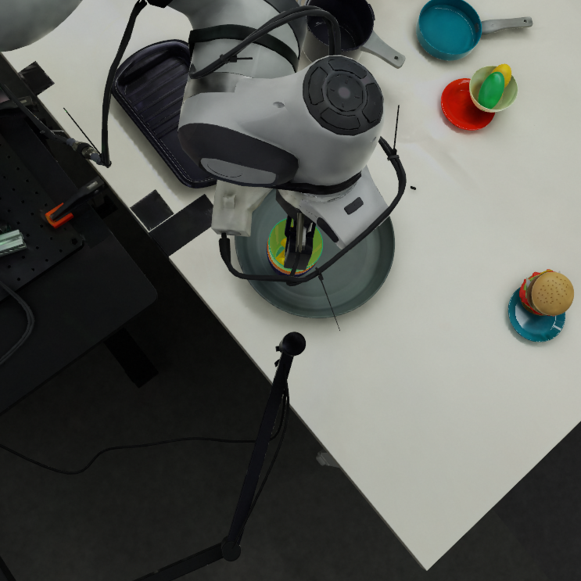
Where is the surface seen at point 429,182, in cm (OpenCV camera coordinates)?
(23.2, -18.0, 113.2)

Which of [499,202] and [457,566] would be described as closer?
[499,202]

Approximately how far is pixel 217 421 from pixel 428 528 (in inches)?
33.80

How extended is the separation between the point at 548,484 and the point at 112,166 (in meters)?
1.43

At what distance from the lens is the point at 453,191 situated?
1133 mm

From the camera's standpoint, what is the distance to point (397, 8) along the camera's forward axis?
119.8cm

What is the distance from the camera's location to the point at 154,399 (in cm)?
176.5

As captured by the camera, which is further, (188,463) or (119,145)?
(188,463)

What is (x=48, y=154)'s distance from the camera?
3.656 ft

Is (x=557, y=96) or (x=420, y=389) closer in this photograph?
(x=420, y=389)

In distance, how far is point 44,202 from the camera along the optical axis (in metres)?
1.08

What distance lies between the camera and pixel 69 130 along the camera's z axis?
1.08 m

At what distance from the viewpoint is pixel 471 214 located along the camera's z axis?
1128mm

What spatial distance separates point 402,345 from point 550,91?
535 mm

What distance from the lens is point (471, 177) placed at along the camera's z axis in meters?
1.14

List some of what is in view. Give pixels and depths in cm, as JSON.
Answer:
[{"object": "small blue pan", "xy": [449, 37], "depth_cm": 119.4}, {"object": "small blue plate", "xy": [553, 324], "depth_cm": 109.5}, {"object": "toy hamburger", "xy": [545, 286], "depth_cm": 103.8}, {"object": "green oval toy", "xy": [498, 74], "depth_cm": 110.7}]

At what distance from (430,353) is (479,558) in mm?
964

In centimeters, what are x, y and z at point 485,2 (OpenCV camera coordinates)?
(34.9, -51.6, 122.1)
